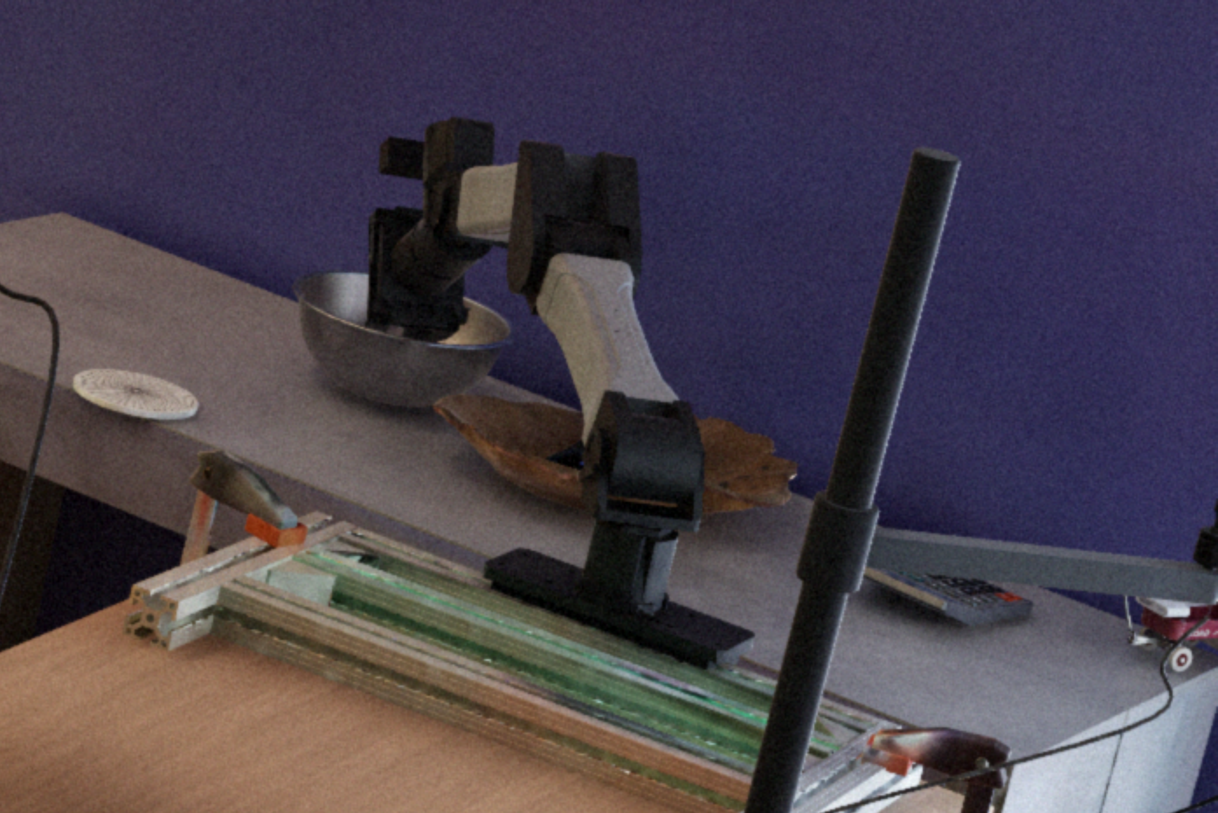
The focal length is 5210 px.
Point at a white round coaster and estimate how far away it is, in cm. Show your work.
Pixel: (159, 397)
Opposite edges: (73, 379), (197, 409)
Span in the image = √((197 − 73)² + (409 − 379)²) = 128 px
Actual span ≈ 10.5 cm
Depth = focal length × actual span / span in the image = 5210 × 10.5 / 128 = 427.4 cm
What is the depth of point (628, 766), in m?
3.624
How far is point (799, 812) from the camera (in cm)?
354.6
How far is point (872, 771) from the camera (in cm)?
366.1
